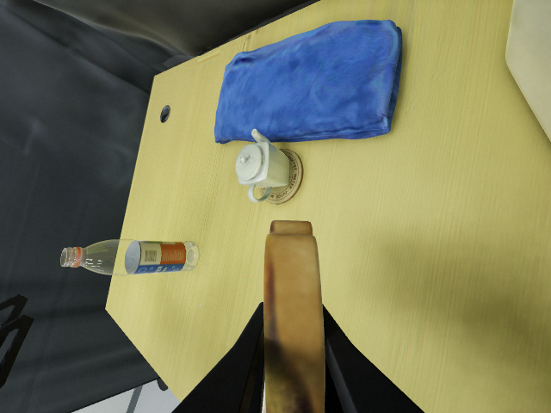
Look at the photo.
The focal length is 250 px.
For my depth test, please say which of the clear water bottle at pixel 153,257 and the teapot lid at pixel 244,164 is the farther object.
The farther one is the clear water bottle.
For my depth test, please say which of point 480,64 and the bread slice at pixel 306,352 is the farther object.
The farther one is point 480,64.
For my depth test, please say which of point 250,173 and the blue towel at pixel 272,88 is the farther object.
The farther one is the blue towel at pixel 272,88.
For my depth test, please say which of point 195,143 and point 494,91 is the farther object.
The farther one is point 195,143.
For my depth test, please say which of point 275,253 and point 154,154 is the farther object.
The farther one is point 154,154.
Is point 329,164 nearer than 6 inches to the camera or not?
No
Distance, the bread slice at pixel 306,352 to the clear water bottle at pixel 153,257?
~17.4 inches
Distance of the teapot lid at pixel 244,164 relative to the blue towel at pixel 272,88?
Estimated: 6.0 inches.
